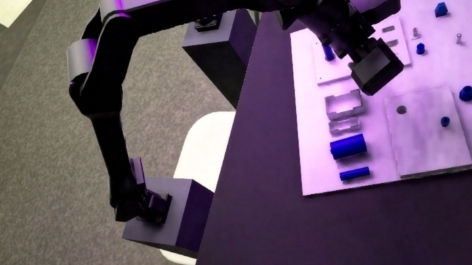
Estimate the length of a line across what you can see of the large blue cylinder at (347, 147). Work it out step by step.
Real size ~ 5.9 cm
Endpoints: (330, 152), (365, 142)
Size in pixels = sqrt((365 - 330)**2 + (152 - 142)**2) = 36 px
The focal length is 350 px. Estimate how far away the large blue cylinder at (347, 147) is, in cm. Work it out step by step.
Depth = focal length * real size / size in pixels = 350 * 5.9 / 36 = 57.4 cm
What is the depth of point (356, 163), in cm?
61.7
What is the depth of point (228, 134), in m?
1.457
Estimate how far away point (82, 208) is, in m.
2.017
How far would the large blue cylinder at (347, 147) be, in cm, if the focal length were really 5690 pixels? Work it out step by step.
Depth = focal length * real size / size in pixels = 5690 * 5.9 / 36 = 932.5 cm
